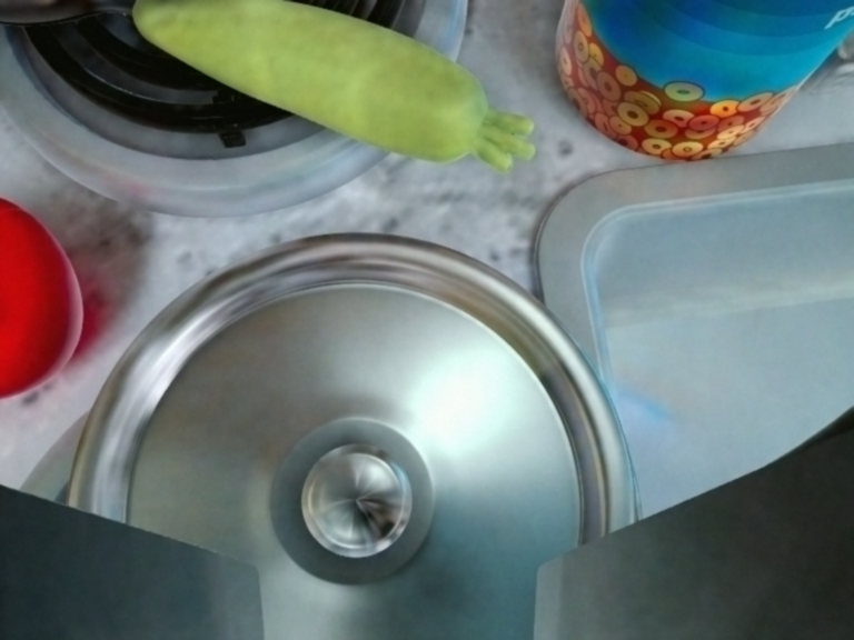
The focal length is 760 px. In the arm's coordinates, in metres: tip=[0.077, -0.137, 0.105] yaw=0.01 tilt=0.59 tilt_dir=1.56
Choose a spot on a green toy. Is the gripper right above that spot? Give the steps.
Green toy: pixel (368, 73)
Where the gripper would land: (403, 577)
Gap right in the picture ~ -0.008 m
Gap up in the picture ~ 0.105 m
Picture right, in the arm's axes = (cos(yaw), sin(yaw)) = (cos(0.01), sin(0.01)) = (1.000, 0.010)
Picture up, in the arm's axes = (-sin(yaw), cos(yaw)) = (-0.010, 1.000)
Move = gap right * picture right + gap up * picture up = -0.008 * (1.000, 0.010) + 0.105 * (-0.010, 1.000) = (-0.009, 0.105) m
New position = tip + move = (0.077, -0.137) + (-0.009, 0.105) = (0.068, -0.032) m
Distance to move = sqrt((-0.009)**2 + 0.105**2) = 0.105 m
Lined up (within 0.02 m)? 0.105 >= 0.02, so no
